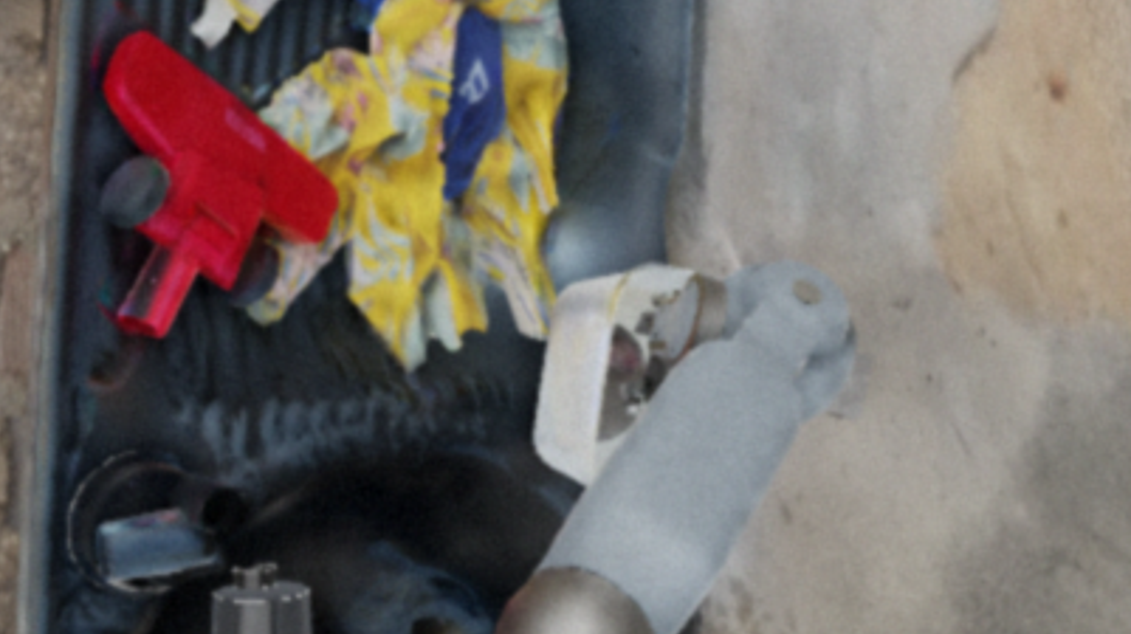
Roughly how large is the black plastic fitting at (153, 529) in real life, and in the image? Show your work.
Physical size ~ 11.3 cm
Edges: (79, 492), (226, 566)
Apparent size = sqrt((226 - 79)**2 + (566 - 492)**2) = 165 px
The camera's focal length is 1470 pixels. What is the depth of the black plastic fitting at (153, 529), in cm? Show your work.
Depth = focal length * physical size / apparent size = 1470 * 11.3 / 165 = 100.7 cm
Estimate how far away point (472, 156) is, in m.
1.253
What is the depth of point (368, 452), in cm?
109.7
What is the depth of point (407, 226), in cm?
119.1
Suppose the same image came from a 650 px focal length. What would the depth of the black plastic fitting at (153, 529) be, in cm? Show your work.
Depth = focal length * physical size / apparent size = 650 * 11.3 / 165 = 44.5 cm
